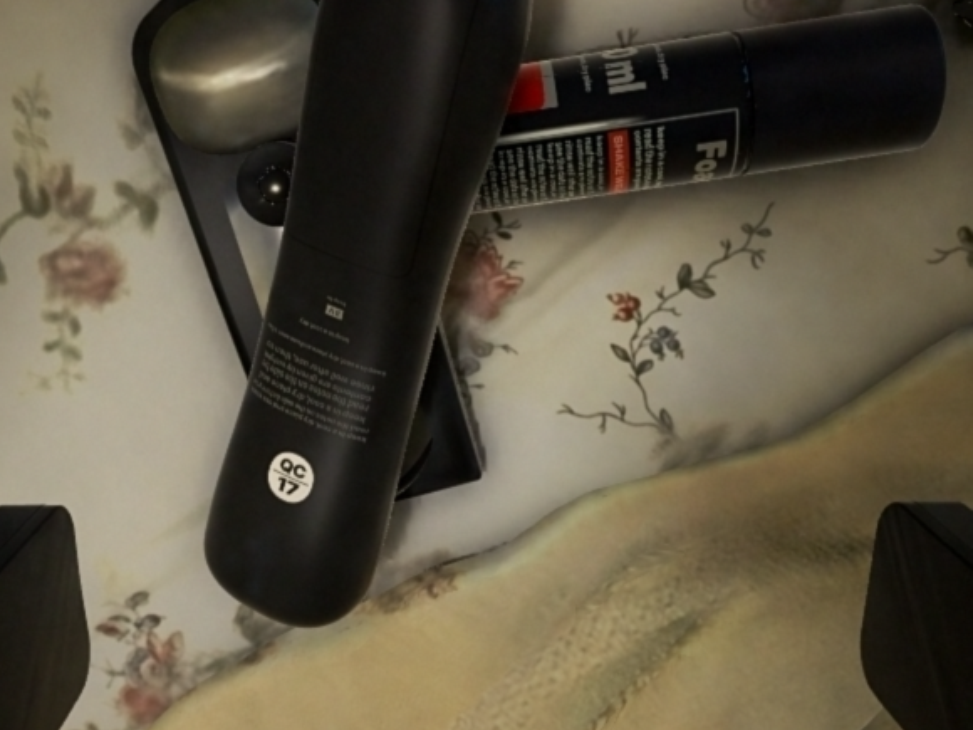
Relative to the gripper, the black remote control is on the left.
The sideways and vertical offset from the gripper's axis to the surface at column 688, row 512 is 68 millimetres right and 64 millimetres down.
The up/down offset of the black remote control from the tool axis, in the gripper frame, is 4 millimetres up.
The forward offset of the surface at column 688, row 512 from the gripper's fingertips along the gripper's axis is 148 millimetres.
